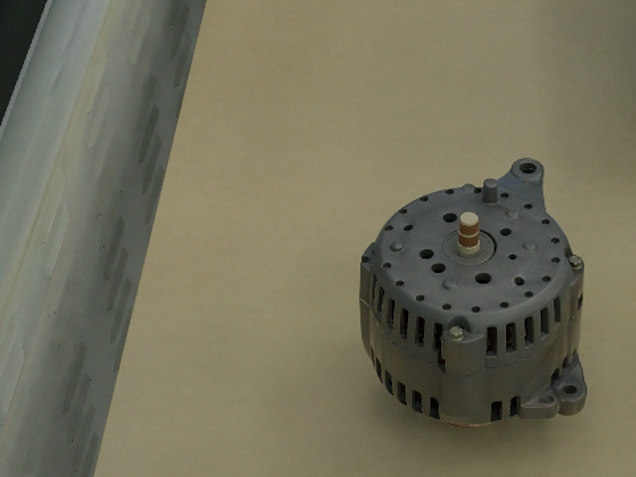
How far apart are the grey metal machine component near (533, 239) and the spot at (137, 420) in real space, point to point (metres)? 0.30 metres
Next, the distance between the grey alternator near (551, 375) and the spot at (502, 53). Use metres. 0.41 metres
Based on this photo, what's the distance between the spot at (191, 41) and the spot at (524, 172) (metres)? 0.66 metres
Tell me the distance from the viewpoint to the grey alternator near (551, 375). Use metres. 1.63 metres
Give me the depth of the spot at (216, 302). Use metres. 1.77 metres
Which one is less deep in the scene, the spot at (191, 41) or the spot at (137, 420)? the spot at (137, 420)
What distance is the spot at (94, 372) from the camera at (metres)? 1.98 metres
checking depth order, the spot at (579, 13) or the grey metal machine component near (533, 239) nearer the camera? the grey metal machine component near (533, 239)
